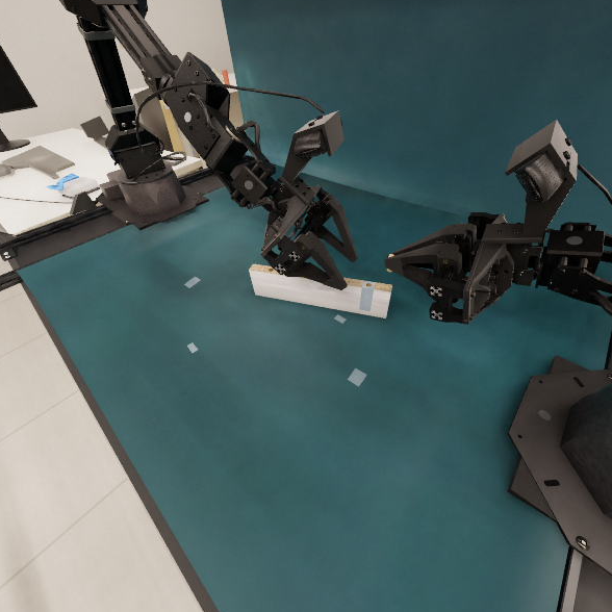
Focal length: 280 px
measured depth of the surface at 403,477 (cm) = 28.0
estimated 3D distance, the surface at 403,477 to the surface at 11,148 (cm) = 203.6
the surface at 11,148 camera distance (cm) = 134.4
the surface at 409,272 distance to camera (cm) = 33.1
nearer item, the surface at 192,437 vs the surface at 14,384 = surface at 192,437
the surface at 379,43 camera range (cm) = 54.7
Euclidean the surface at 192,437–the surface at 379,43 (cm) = 76.0
